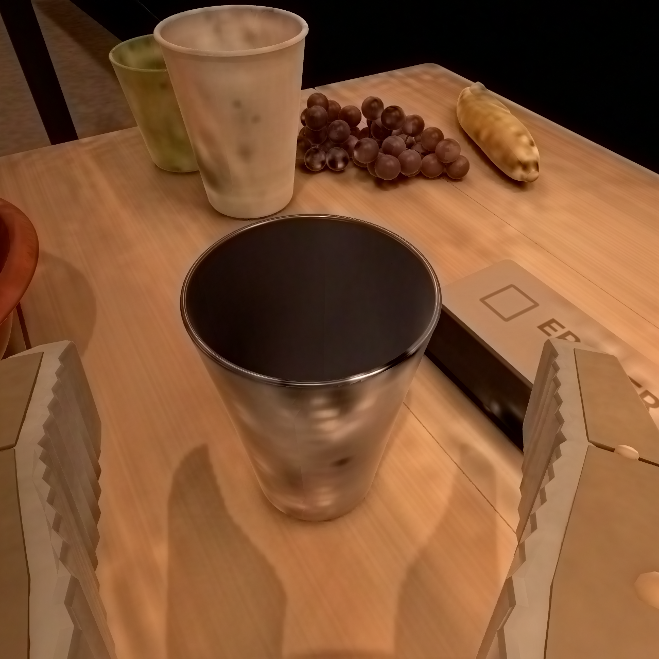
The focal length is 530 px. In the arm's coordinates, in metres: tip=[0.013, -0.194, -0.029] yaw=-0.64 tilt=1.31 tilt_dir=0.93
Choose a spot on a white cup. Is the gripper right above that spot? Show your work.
White cup: at (228, 126)
Where the gripper would land: (313, 416)
Offset right in the image ≈ -0.054 m
Offset up in the image ≈ 0.212 m
Image right, in the arm's axes = (cos(yaw), sin(yaw)) = (cos(-0.64), sin(-0.64)) = (0.802, -0.597)
Image up, in the arm's axes = (-sin(yaw), cos(yaw)) = (0.597, 0.802)
Move = offset right × image right + offset up × image up = -0.054 × (0.802, -0.597) + 0.212 × (0.597, 0.802) = (0.083, 0.202) m
Goal = tip + move = (0.013, -0.194) + (0.083, 0.202) = (0.096, 0.008) m
Distance to move = √(0.083² + 0.202²) = 0.218 m
Lined up (within 0.02 m)? 0.218 ≥ 0.02, so no
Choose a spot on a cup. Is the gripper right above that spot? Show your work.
Cup: at (295, 323)
Where the gripper would land: (313, 416)
Offset right in the image ≈ -0.010 m
Offset up in the image ≈ 0.061 m
Image right, in the arm's axes = (cos(yaw), sin(yaw)) = (cos(-0.64), sin(-0.64)) = (0.802, -0.597)
Image up, in the arm's axes = (-sin(yaw), cos(yaw)) = (0.597, 0.802)
Move = offset right × image right + offset up × image up = -0.010 × (0.802, -0.597) + 0.061 × (0.597, 0.802) = (0.028, 0.055) m
Goal = tip + move = (0.013, -0.194) + (0.028, 0.055) = (0.041, -0.139) m
Distance to move = √(0.028² + 0.055²) = 0.062 m
Lined up (within 0.02 m)? 0.062 ≥ 0.02, so no
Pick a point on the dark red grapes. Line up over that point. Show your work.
Dark red grapes: at (382, 152)
Where the gripper would land: (313, 416)
Offset right in the image ≈ 0.042 m
Offset up in the image ≈ 0.288 m
Image right, in the arm's axes = (cos(yaw), sin(yaw)) = (cos(-0.64), sin(-0.64)) = (0.802, -0.597)
Image up, in the arm's axes = (-sin(yaw), cos(yaw)) = (0.597, 0.802)
Move = offset right × image right + offset up × image up = 0.042 × (0.802, -0.597) + 0.288 × (0.597, 0.802) = (0.206, 0.206) m
Goal = tip + move = (0.013, -0.194) + (0.206, 0.206) = (0.219, 0.012) m
Distance to move = √(0.206² + 0.206²) = 0.291 m
Already lined up (within 0.02 m)? 0.291 ≥ 0.02, so no
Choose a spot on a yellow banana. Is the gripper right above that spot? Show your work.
Yellow banana: at (507, 131)
Where the gripper would land: (313, 416)
Offset right in the image ≈ 0.134 m
Offset up in the image ≈ 0.293 m
Image right, in the arm's axes = (cos(yaw), sin(yaw)) = (cos(-0.64), sin(-0.64)) = (0.802, -0.597)
Image up, in the arm's axes = (-sin(yaw), cos(yaw)) = (0.597, 0.802)
Move = offset right × image right + offset up × image up = 0.134 × (0.802, -0.597) + 0.293 × (0.597, 0.802) = (0.282, 0.155) m
Goal = tip + move = (0.013, -0.194) + (0.282, 0.155) = (0.295, -0.039) m
Distance to move = √(0.282² + 0.155²) = 0.322 m
Lined up (within 0.02 m)? 0.322 ≥ 0.02, so no
